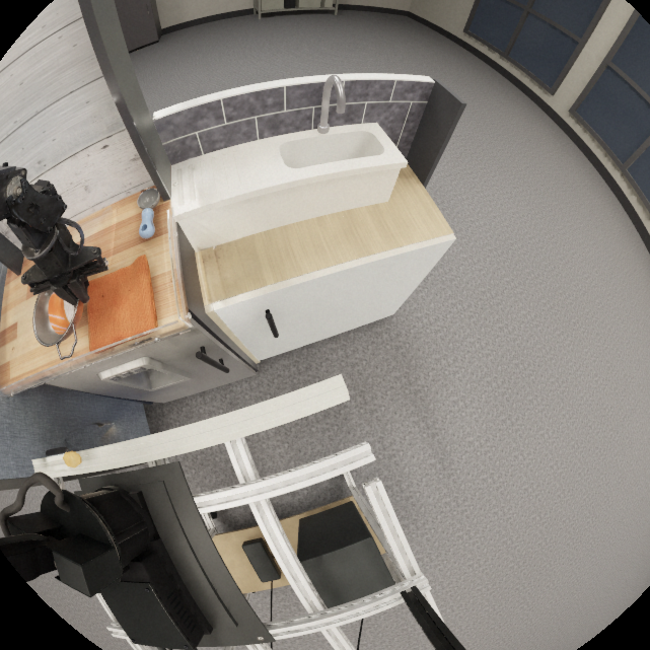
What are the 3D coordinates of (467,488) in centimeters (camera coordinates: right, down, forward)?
(47.9, 57.2, 79.8)

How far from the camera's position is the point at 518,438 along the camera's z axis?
2.796ft

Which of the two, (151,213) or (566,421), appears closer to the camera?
(151,213)

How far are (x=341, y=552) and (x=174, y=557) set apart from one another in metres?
0.351

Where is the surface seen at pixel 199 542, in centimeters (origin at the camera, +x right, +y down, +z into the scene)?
(-13.6, 23.2, 22.7)

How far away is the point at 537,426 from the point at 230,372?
1116 millimetres

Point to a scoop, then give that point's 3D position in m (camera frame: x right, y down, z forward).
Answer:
(147, 204), at (-0.265, -0.172, 0.344)

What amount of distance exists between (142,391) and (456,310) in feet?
3.374

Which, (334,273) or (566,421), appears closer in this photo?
(334,273)

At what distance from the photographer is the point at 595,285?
3.592 ft

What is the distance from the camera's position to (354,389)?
34.82 inches

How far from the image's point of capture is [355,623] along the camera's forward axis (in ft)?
2.051

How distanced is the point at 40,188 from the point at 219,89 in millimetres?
1942

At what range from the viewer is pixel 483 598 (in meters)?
0.644

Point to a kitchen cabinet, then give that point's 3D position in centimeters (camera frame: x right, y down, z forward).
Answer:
[379,290], at (12.3, -7.7, 63.5)

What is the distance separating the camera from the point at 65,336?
0.746 ft

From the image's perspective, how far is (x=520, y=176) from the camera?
1.279 metres

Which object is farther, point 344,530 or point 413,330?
point 413,330

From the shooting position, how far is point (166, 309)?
305 millimetres

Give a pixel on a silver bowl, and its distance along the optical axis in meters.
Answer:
[41,334], 0.227 meters
